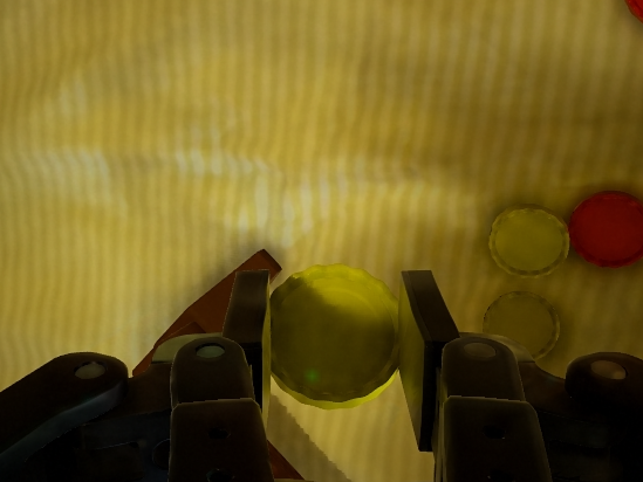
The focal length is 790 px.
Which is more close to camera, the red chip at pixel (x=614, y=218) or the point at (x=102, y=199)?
Looks like the red chip at pixel (x=614, y=218).
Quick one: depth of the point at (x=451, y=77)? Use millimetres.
Depth: 323 millimetres.
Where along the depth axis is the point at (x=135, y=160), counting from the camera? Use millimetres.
Looks like 367 millimetres.
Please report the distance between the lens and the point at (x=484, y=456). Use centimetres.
9.2 centimetres, roughly.
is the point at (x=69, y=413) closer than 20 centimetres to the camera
Yes.
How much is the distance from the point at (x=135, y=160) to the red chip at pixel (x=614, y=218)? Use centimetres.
About 21.1 centimetres, straight-line.
